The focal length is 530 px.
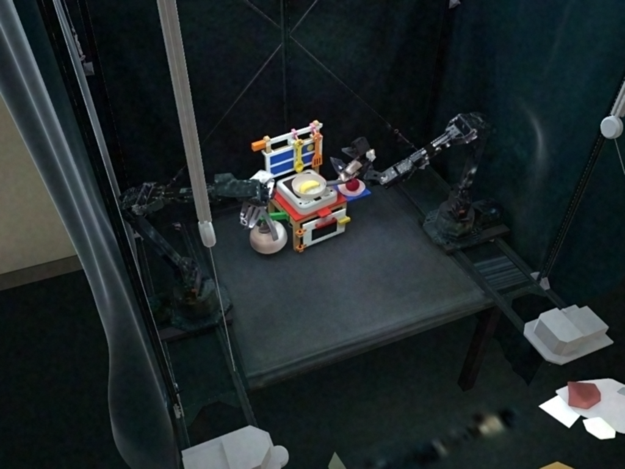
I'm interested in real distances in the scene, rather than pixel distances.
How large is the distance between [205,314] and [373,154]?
2.474 ft

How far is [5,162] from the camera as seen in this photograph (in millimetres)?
2329

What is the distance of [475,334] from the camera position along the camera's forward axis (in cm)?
207.7

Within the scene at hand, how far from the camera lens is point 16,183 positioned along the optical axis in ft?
7.90

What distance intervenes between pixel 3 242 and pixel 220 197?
177.2 centimetres

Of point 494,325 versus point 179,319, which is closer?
point 179,319

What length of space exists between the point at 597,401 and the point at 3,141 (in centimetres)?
249.3

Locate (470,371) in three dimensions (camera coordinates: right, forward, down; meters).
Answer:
(0.660, 2.190, 0.571)

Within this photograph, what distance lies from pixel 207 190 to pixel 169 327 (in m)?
0.49

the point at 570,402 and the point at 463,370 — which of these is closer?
the point at 570,402

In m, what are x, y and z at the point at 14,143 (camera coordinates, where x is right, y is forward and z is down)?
(-1.299, 2.291, -0.398)

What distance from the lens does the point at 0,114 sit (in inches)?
86.45

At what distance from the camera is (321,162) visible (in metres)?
1.89

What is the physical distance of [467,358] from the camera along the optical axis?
2188mm

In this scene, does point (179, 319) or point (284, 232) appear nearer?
point (179, 319)

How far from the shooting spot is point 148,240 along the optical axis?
1.43 meters

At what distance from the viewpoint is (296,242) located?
1.82m
